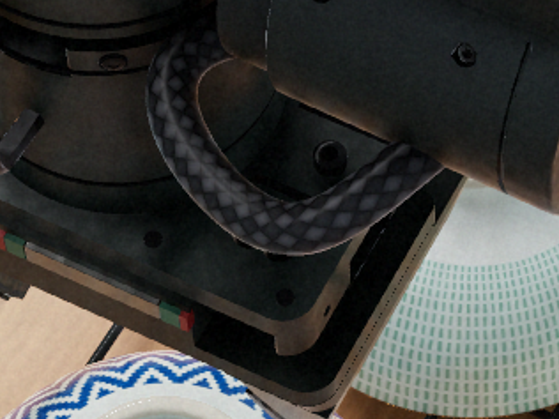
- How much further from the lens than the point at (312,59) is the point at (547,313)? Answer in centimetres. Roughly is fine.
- 33 cm.
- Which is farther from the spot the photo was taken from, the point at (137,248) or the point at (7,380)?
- The point at (7,380).
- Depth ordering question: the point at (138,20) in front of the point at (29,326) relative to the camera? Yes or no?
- Yes.
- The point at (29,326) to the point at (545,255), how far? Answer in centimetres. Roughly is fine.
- 15 cm.
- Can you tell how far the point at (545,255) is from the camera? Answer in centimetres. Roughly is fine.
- 93 cm.
